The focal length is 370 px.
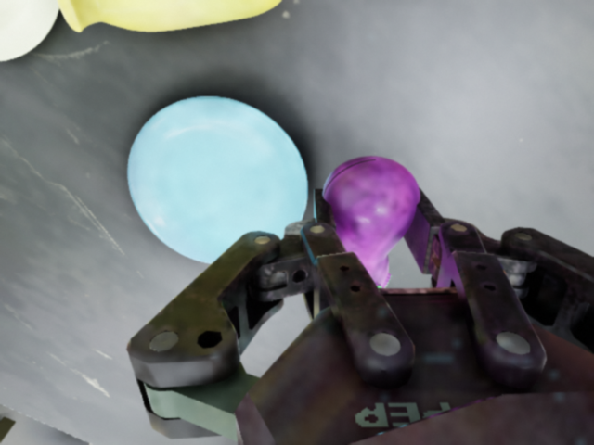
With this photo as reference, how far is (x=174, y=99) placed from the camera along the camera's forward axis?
0.199m

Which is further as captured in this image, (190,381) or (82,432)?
(82,432)

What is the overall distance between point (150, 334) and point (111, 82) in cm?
16.2

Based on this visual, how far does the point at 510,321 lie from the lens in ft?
0.260

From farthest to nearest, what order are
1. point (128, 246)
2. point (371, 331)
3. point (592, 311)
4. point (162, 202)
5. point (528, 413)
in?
point (128, 246) → point (162, 202) → point (592, 311) → point (371, 331) → point (528, 413)

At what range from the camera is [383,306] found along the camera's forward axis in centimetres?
8.4

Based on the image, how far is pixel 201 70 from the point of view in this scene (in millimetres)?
192

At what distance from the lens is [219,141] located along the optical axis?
20.1cm

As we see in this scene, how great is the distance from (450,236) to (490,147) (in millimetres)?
117

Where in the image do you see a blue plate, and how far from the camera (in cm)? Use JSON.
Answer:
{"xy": [195, 208], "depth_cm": 21.9}

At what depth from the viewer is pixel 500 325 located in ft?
0.256

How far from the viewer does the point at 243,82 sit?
0.195 metres

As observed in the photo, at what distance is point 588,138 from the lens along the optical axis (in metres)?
0.206

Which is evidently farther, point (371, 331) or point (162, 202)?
point (162, 202)

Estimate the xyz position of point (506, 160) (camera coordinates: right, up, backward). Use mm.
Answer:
(119, 35, -213)

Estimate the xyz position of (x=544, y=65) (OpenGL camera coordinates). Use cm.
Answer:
(12.6, 8.0, -19.0)

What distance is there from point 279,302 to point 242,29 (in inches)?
5.36

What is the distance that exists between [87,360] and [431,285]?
27.3cm
